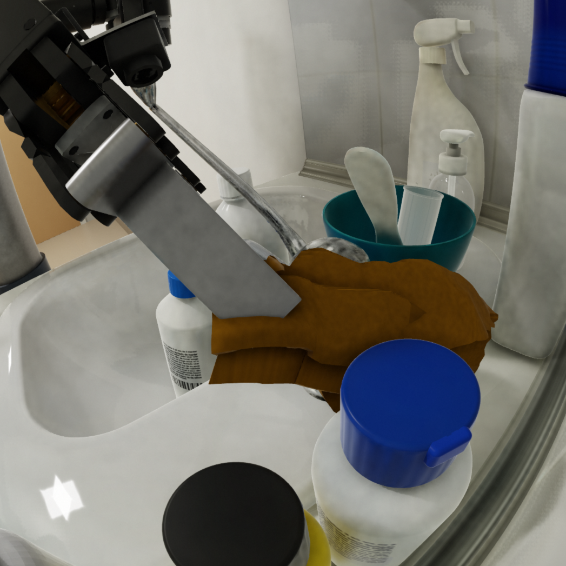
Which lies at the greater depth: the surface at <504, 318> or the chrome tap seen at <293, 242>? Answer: surface at <504, 318>
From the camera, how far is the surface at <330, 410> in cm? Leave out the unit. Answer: 21.7
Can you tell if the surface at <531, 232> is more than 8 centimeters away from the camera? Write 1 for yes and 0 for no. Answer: 1
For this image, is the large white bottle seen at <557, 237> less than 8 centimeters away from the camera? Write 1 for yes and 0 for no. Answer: 0
